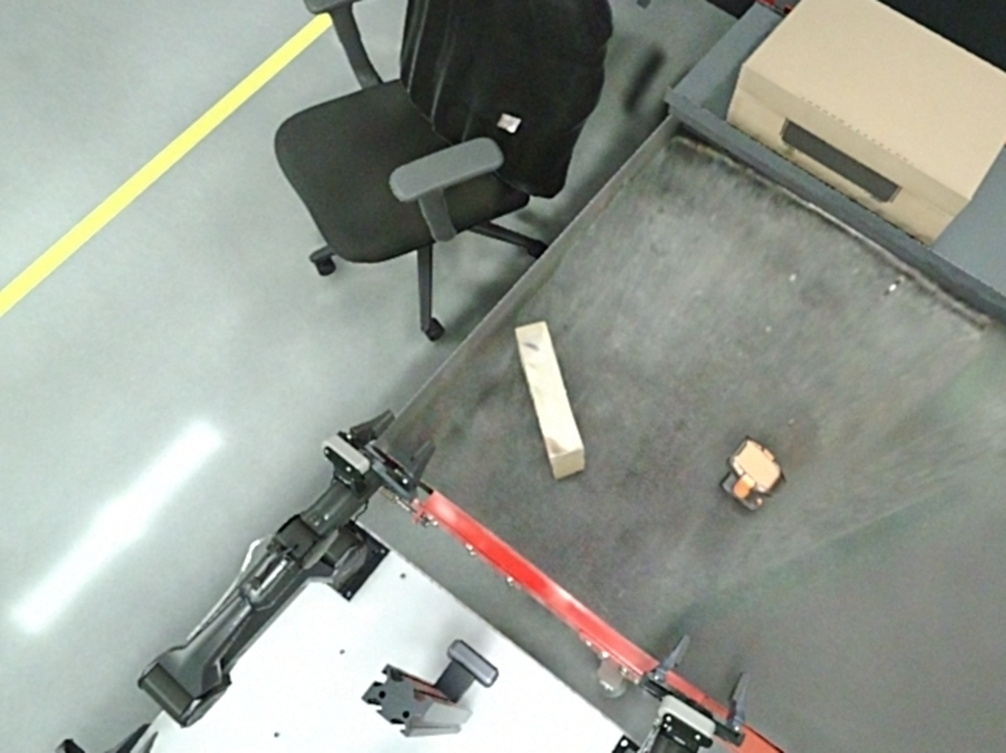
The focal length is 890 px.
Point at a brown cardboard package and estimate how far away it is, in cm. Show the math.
Position in the image: (563, 460)
Edges: (529, 325), (572, 473)
Size in pixels = √((572 − 529)² + (473 − 325)²) = 154 px
Actual size ≈ 26.8 cm
Depth = focal length × actual size / size in pixels = 890 × 26.8 / 154 = 154.9 cm
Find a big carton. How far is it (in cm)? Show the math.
Position in the image: (836, 101)
Edges: (767, 37), (987, 171)
Size in pixels = √((987 − 767)² + (171 − 37)²) = 258 px
Actual size ≈ 47.6 cm
Depth = focal length × actual size / size in pixels = 890 × 47.6 / 258 = 164.2 cm
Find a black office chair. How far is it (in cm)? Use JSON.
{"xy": [447, 134], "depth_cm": 217.2}
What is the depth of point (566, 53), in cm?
182.3
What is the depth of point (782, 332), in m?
1.692
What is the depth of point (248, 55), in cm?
287.5
